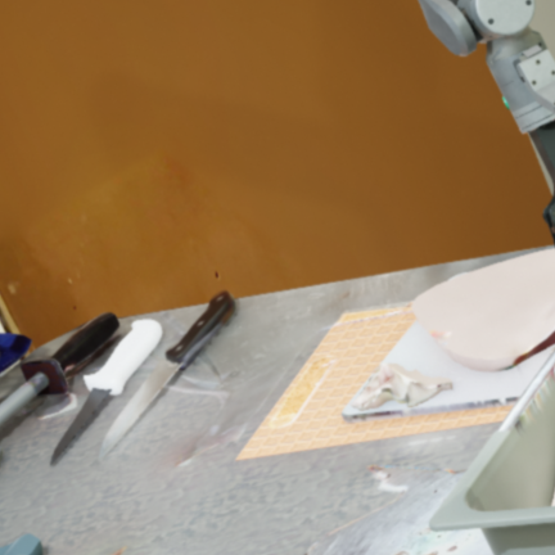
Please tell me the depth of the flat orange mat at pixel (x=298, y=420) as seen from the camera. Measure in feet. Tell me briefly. Estimated at 9.8 ft.
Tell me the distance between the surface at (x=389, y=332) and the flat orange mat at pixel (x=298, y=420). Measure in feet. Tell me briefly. Looks like 0.6 ft.
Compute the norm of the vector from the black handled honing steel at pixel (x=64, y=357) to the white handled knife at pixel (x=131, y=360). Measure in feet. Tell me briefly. Straight line: 0.3 ft.
